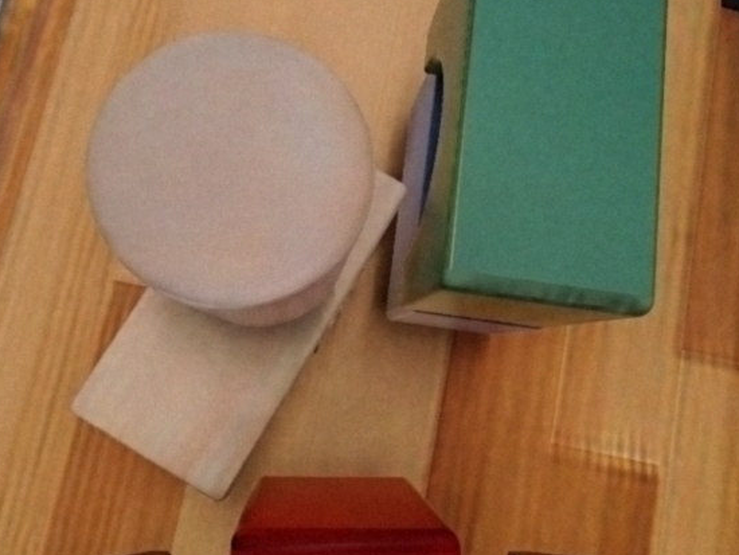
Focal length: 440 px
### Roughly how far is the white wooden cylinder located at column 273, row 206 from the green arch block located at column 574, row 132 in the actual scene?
Around 48 millimeters

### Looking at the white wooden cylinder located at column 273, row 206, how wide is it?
Around 28 millimeters

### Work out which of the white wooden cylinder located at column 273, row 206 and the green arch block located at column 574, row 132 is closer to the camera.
The white wooden cylinder

